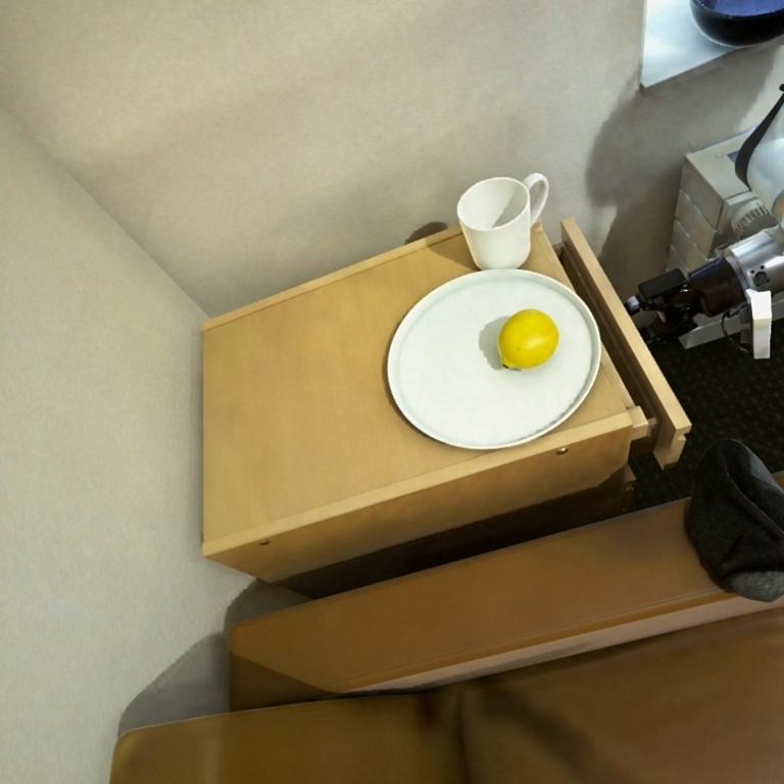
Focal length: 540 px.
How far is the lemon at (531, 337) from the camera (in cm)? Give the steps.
Physical size: about 7.1 cm
Edge pixels: (497, 345), (558, 332)
Apparent size = sqrt((558 - 497)^2 + (345 - 332)^2) = 62 px
Distance from the camera = focal length * physical size / apparent size = 540 * 7.1 / 62 = 61.8 cm
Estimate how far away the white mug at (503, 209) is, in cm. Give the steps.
Physical size: about 11.7 cm
Edge pixels: (500, 177), (509, 268)
Apparent size = sqrt((509 - 500)^2 + (268 - 177)^2) = 91 px
Distance from the camera = focal length * physical size / apparent size = 540 * 11.7 / 91 = 69.4 cm
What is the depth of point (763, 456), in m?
1.201
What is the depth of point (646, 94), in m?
0.797
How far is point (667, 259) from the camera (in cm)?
113.4
